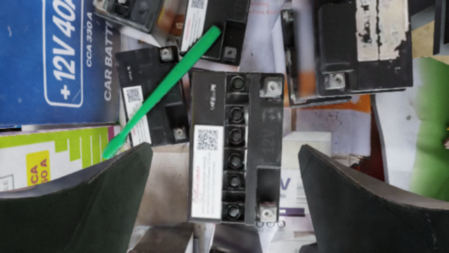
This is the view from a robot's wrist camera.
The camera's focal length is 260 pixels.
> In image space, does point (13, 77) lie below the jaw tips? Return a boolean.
False.
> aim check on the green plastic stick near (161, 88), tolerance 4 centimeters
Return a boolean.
False
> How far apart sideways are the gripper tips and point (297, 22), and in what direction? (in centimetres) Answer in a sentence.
The lateral offset of point (297, 22) from the gripper fingertips is 7.1 centimeters right.
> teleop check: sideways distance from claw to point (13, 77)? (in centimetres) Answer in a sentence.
Lining my fingers up with point (13, 77) takes a sideways move of 16.5 centimeters left.
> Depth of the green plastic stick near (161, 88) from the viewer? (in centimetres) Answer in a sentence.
The photo places the green plastic stick near (161, 88) at a depth of 28.4 centimeters.
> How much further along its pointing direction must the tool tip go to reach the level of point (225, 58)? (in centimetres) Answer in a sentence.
The along-axis distance from the fingertips to point (225, 58) works out to 16.3 centimeters.
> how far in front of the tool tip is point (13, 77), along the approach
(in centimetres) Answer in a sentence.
In the pointing direction, the distance still to close between the jaws and point (13, 77) is 6.5 centimeters.
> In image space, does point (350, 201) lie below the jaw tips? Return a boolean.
True.
